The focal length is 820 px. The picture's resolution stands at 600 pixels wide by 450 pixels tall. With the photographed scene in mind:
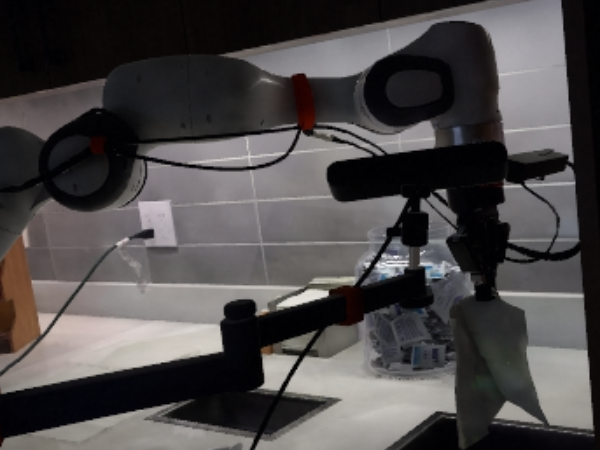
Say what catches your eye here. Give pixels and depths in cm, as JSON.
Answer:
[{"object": "white napkin", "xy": [497, 368], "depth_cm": 110.8}]

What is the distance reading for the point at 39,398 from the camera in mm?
593

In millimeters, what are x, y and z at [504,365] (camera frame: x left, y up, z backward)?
(-276, -188, -1091)

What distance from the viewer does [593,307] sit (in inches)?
28.22

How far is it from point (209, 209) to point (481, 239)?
1.073 meters

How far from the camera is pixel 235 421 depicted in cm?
152.9

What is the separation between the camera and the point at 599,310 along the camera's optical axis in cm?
71.4

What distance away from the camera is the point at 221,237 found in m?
2.012

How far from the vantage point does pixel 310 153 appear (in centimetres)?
179.3

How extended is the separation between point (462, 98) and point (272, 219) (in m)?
0.933

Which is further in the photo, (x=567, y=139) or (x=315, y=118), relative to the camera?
(x=567, y=139)

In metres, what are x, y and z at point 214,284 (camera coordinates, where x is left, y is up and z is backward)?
(0.215, -0.149, -2.061)

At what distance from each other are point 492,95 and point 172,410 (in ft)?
2.611

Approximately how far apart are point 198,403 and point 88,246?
980 millimetres

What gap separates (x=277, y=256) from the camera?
1.912 metres

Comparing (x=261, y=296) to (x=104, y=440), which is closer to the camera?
(x=104, y=440)

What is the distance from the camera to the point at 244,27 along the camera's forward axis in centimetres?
141.7
